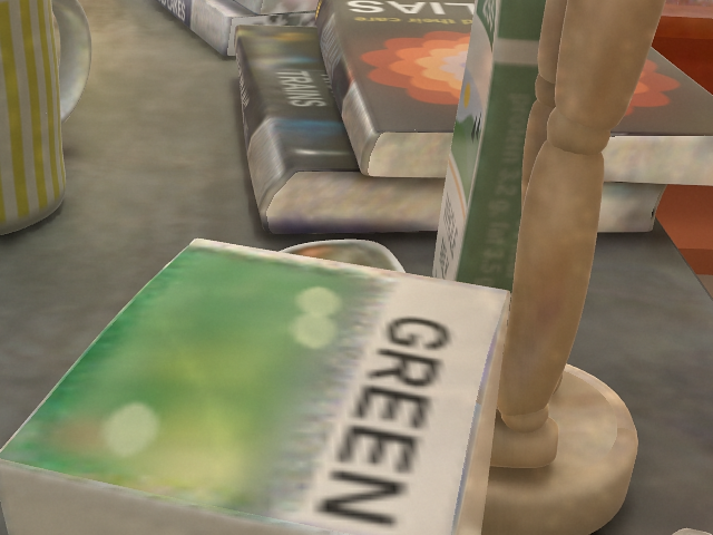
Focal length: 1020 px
Checking: how far is the spot at [248, 187] from my camera right now? Report lengths in inches.
=> 17.7
Of the spot at [116, 412] and the spot at [703, 360], which one is farther from the camera?
=> spot at [703, 360]
How much extra depth does the spot at [341, 28] have over the spot at [545, 372]? Report lengths in inches.
=> 10.2
How far away from the viewer does the spot at [529, 169] sit? Report lengths in inches.
=> 10.2
Find the real distance, not the image one, between the spot at [116, 412] and the spot at [545, 372]. Report lengths in inches.
=> 4.3
the camera and the spot at [389, 229] less than 37 inches apart? Return a boolean.
=> true
how far apart the spot at [341, 28] and the spot at [248, 187]
Report lengths in inches.
=> 4.1
